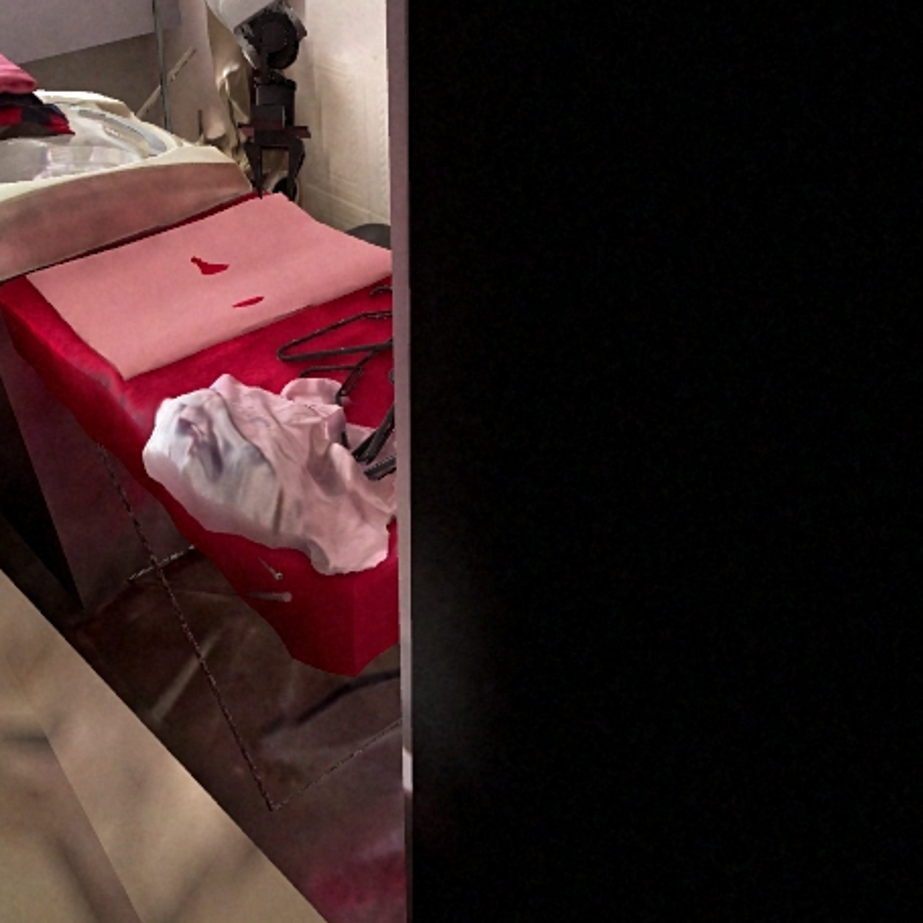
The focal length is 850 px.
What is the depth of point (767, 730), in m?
0.498
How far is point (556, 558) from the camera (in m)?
0.559
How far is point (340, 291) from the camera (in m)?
1.311
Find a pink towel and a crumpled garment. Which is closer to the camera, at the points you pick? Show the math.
Pink towel: at (161, 291), depth ≈ 135.5 cm
Crumpled garment: at (259, 448), depth ≈ 97.4 cm
Depths: 97.4 < 135.5
Closer: crumpled garment
